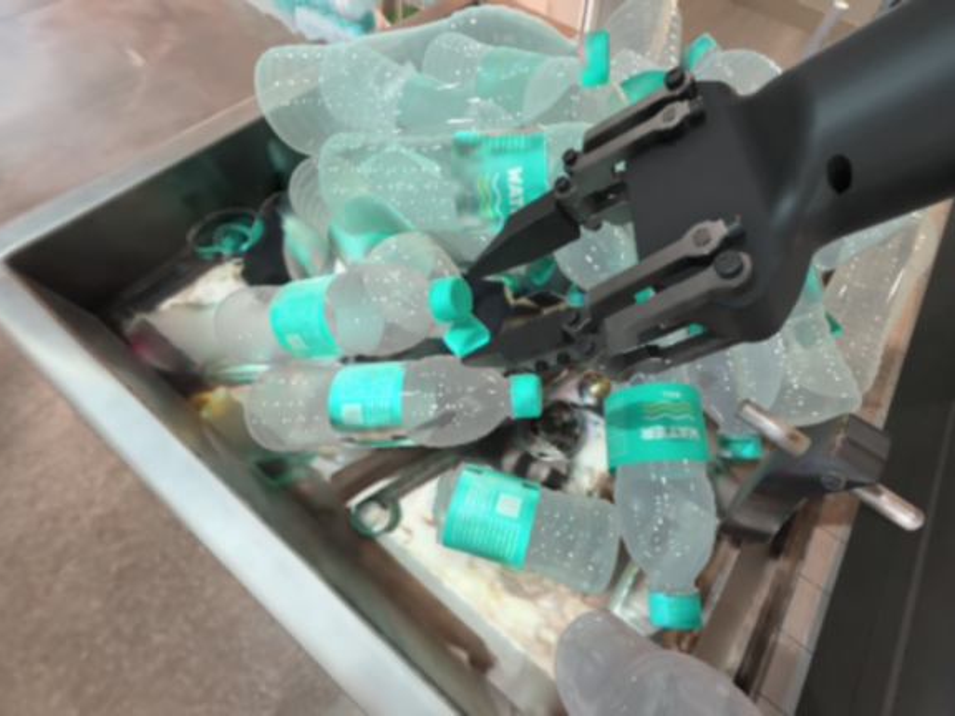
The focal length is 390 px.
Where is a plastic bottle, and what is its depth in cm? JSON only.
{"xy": [476, 67], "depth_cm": 25.2}
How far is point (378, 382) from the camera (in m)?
0.27
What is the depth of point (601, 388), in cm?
33.5
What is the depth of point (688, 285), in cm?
10.2
